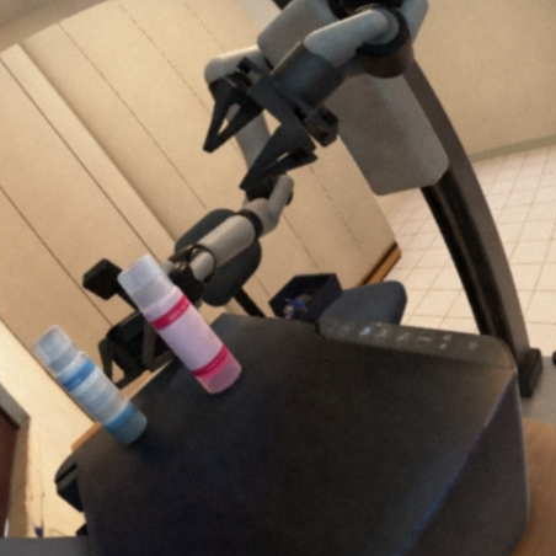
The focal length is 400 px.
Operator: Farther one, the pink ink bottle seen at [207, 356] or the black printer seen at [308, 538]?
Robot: The pink ink bottle sits farther back.
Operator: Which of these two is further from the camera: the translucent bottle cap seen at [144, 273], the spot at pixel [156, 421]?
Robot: It would be the spot at pixel [156, 421].
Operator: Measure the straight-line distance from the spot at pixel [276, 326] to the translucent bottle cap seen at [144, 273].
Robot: About 14.3 centimeters apart.
